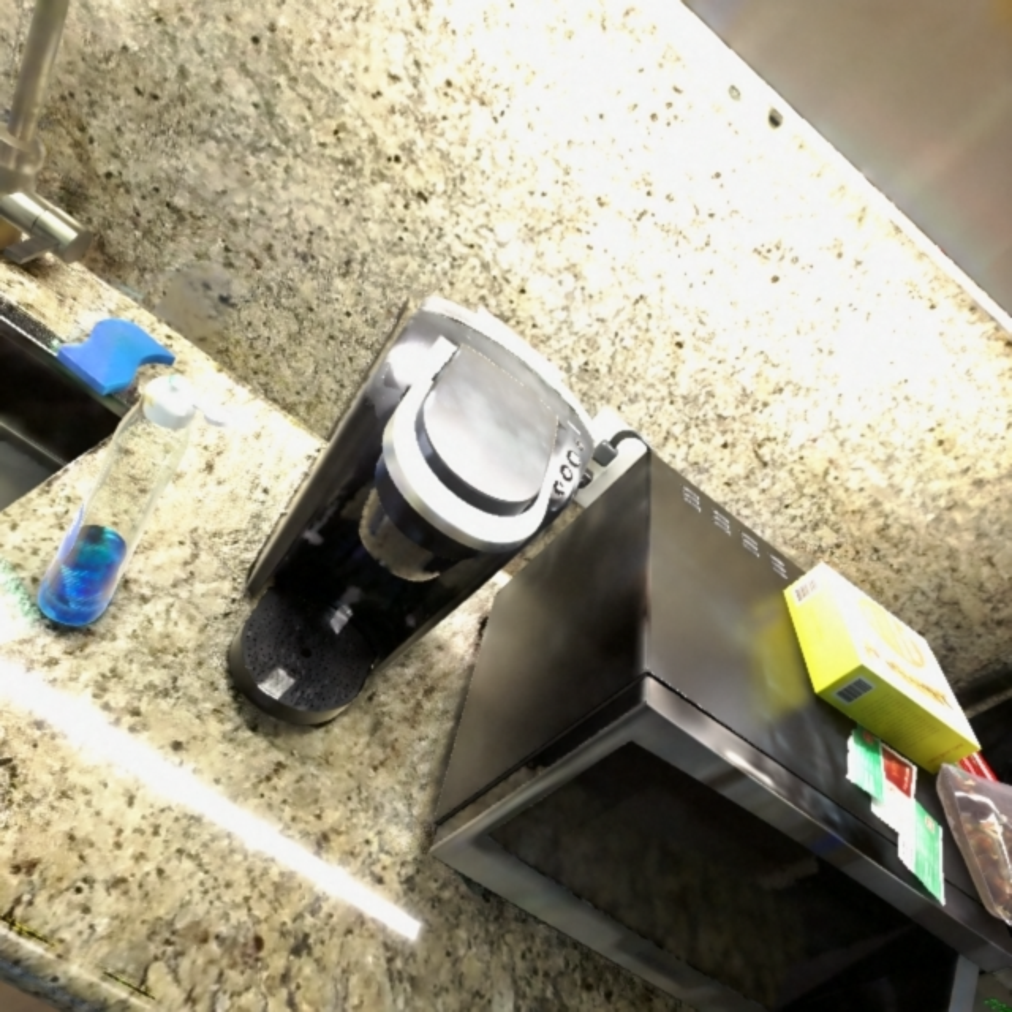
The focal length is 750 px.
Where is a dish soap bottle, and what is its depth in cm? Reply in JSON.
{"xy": [147, 459], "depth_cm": 49.5}
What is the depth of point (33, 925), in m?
0.457
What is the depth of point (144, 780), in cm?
54.9
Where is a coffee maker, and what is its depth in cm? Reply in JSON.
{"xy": [419, 525], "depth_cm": 51.6}
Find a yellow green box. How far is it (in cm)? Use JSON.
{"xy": [910, 702], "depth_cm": 61.9}
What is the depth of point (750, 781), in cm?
49.7
